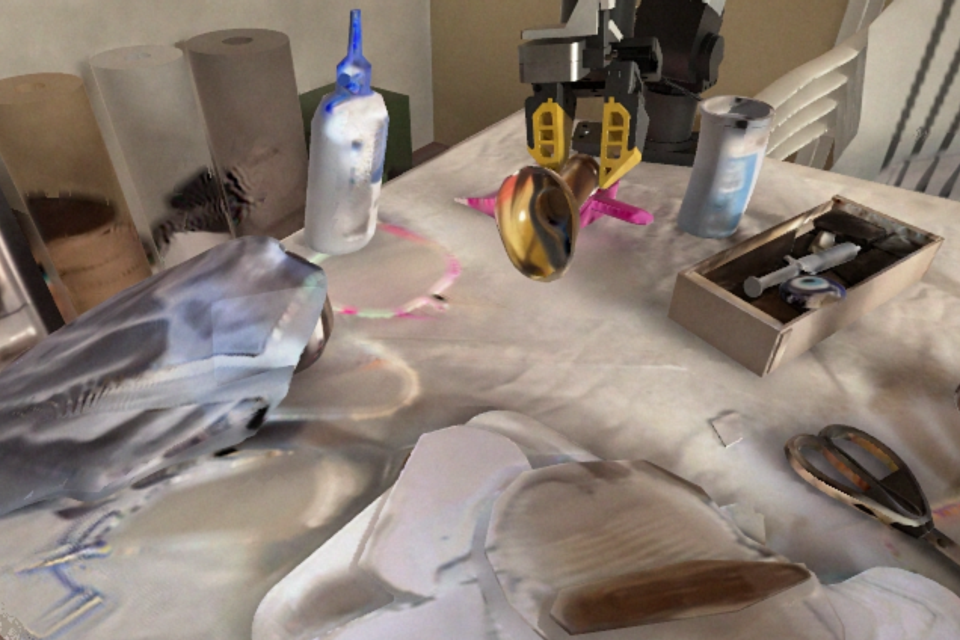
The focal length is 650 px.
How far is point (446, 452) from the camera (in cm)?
38.0
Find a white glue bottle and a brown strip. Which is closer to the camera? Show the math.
White glue bottle: at (343, 165), depth ≈ 52.5 cm
Brown strip: at (711, 590), depth ≈ 30.4 cm
Comparison: 30.4 < 52.5
Closer: brown strip
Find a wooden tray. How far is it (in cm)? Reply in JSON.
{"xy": [743, 332], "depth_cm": 45.0}
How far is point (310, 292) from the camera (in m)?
0.405
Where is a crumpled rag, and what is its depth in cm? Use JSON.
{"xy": [83, 415], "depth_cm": 38.1}
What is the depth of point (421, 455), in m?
0.378
